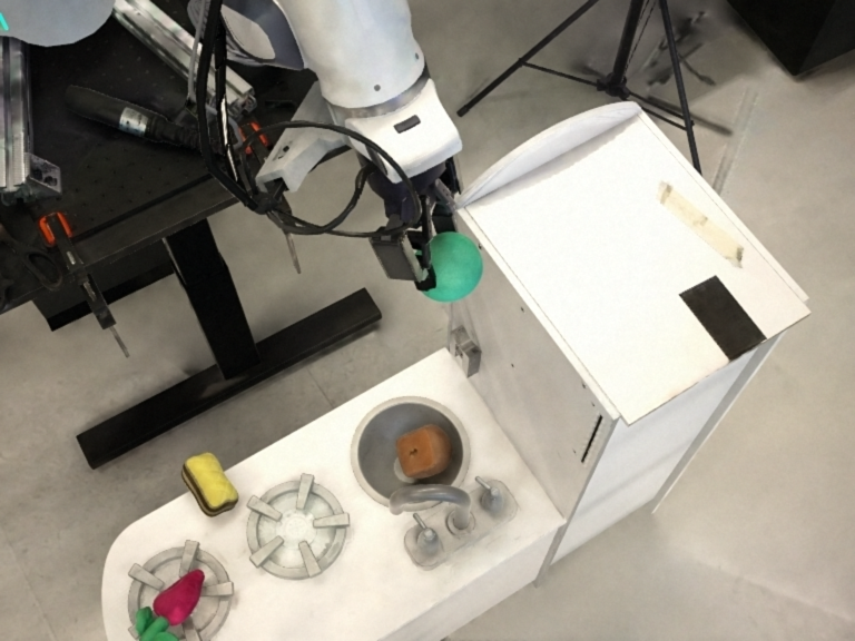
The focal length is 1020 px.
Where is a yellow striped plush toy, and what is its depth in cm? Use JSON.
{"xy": [216, 502], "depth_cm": 132.4}
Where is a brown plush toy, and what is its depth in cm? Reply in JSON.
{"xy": [414, 457], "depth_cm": 140.6}
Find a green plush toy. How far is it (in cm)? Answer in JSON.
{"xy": [464, 275], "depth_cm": 95.7}
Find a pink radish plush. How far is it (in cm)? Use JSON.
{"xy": [182, 591], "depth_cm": 125.2}
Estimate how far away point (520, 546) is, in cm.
134.7
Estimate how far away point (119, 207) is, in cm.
126.5
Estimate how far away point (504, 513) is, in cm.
135.1
